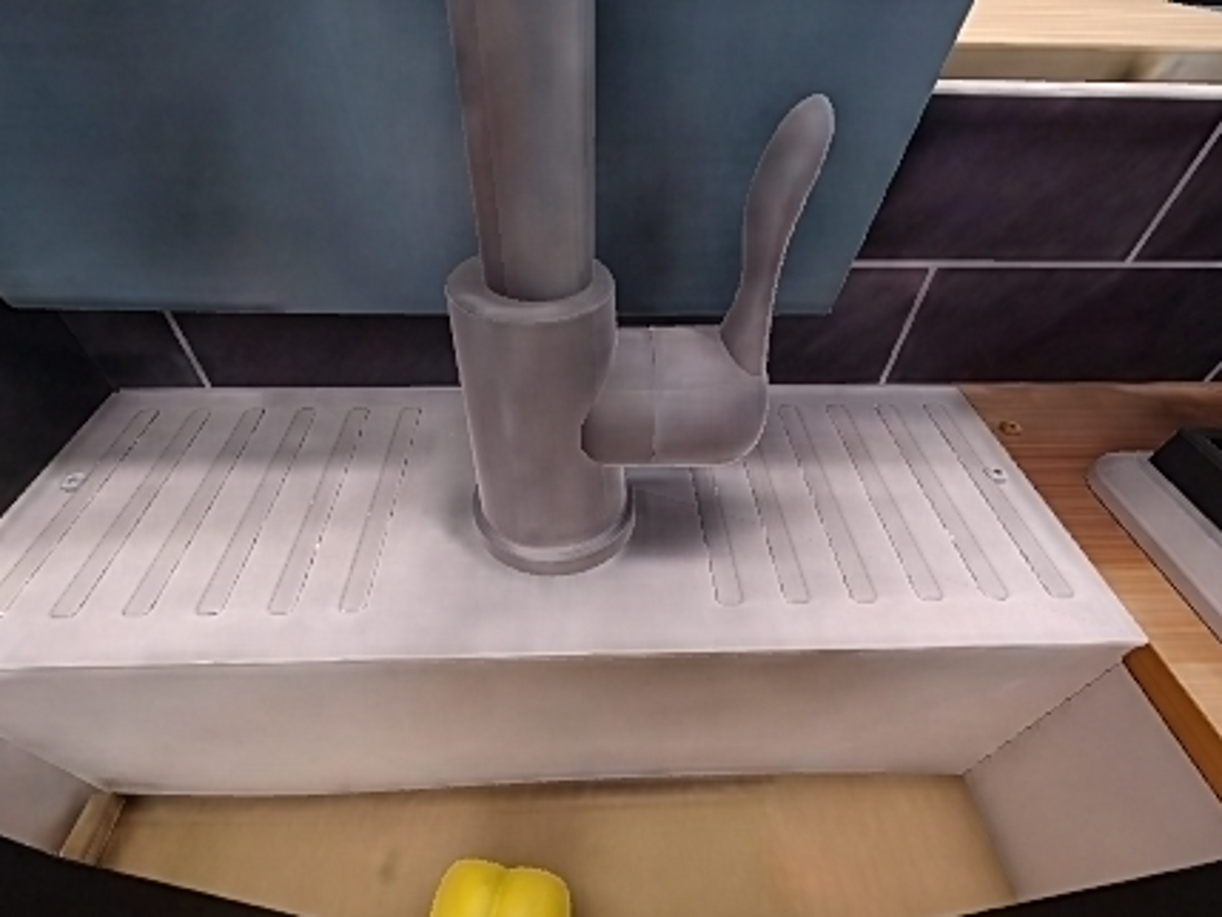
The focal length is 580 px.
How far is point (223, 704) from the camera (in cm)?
16.2
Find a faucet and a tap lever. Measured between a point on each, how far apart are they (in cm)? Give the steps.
Faucet: pixel (528, 183), depth ≈ 10.2 cm
Tap lever: pixel (707, 365), depth ≈ 13.2 cm
Gap across the image ≈ 4.5 cm
Depth gap = 13.2 − 10.2 = 3.0 cm
Distance = √(gap across the image² + depth gap²) = √(4.5² + 3.0²) = 5.4 cm
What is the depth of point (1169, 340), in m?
0.216
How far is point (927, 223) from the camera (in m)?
0.181
